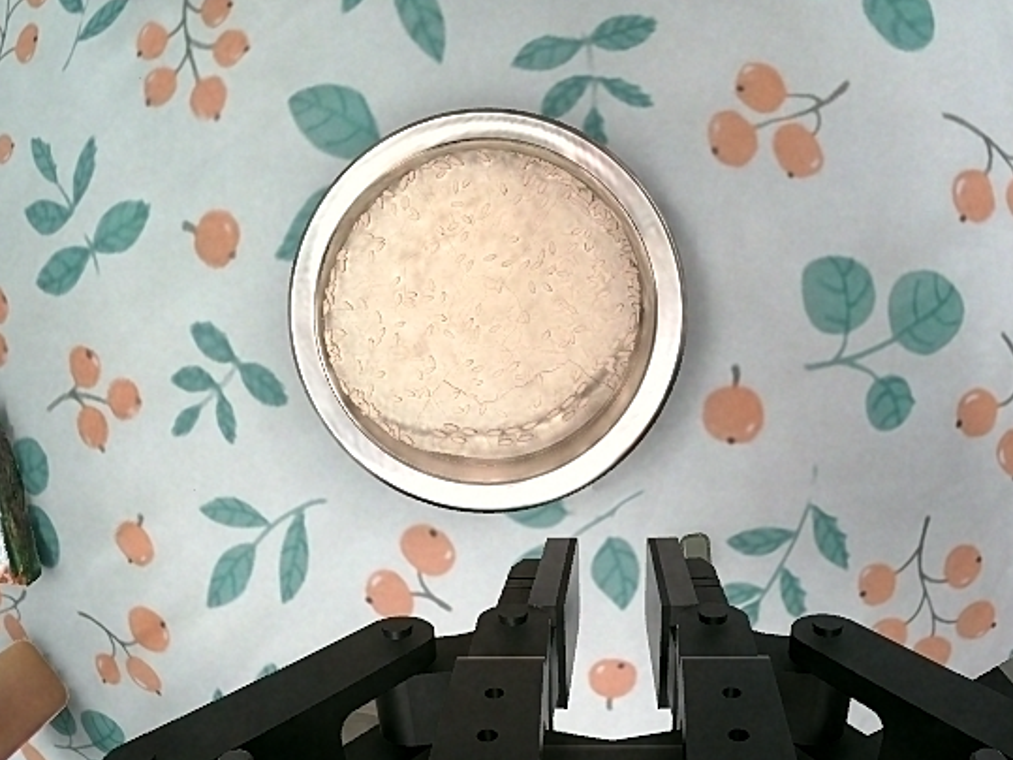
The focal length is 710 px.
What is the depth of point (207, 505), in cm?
28.7
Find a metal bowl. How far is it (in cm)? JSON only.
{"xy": [523, 484], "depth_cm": 24.1}
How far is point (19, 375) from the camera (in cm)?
27.8
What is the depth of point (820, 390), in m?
0.268
